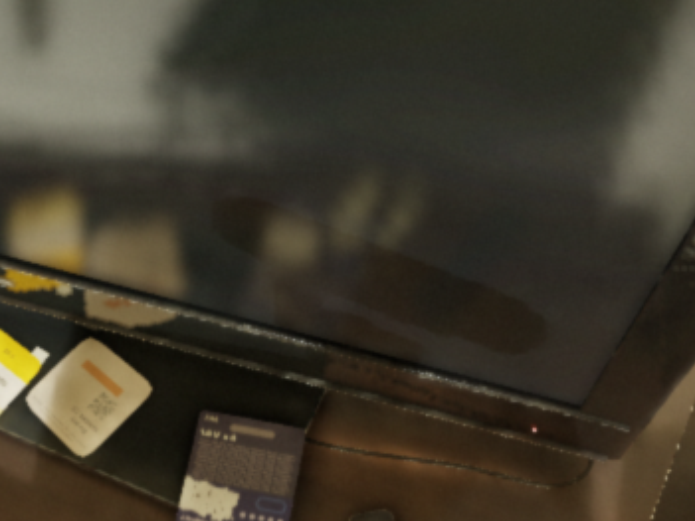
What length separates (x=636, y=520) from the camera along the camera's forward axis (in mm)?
1095

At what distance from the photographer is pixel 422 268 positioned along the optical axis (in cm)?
87.9

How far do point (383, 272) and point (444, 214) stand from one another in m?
0.099

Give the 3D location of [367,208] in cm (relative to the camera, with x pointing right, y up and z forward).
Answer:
(1.1, 3.1, 82.8)

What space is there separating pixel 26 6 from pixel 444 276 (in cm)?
31.7

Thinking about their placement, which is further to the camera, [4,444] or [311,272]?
[4,444]

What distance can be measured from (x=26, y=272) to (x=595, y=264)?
17.54 inches

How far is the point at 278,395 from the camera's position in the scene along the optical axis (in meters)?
1.113

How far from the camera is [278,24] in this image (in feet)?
2.244

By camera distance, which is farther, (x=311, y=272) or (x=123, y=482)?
(x=123, y=482)

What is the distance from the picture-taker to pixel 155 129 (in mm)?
806

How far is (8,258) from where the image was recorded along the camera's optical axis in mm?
1035

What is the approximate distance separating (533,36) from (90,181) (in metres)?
0.353

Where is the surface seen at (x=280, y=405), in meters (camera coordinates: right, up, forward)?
(-0.054, -0.117, 1.109)

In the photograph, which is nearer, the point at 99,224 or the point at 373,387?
the point at 99,224

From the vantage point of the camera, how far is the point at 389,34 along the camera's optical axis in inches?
26.38

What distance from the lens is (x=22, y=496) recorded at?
3.507ft
